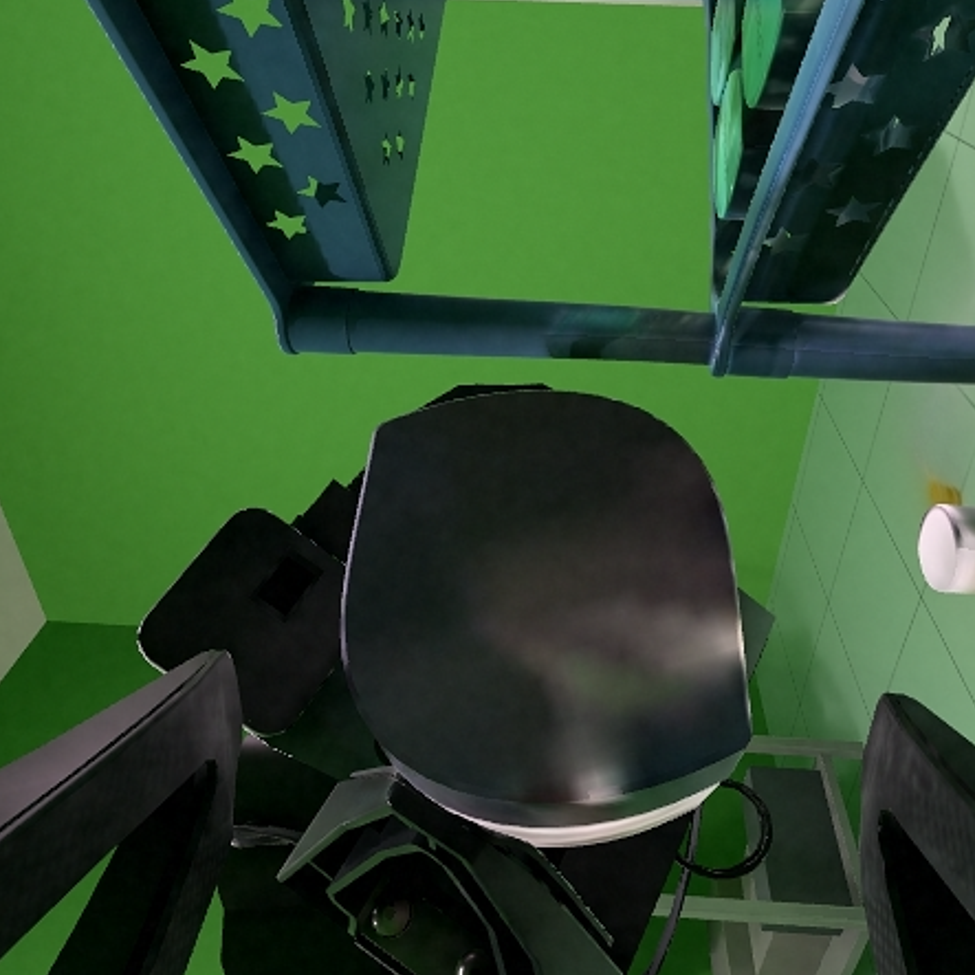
Measure how far the surface at (502, 351) is from the gripper's fingertips. Report lengths in cm. -> Approximately 17.9 centimeters.
Gripper aimed at the surface at (445, 535), within 1 centimeter? -> No.
Forward distance along the gripper's axis, fingertips to the surface at (445, 535)? Report lengths in cm. -> Approximately 1.4 centimeters.
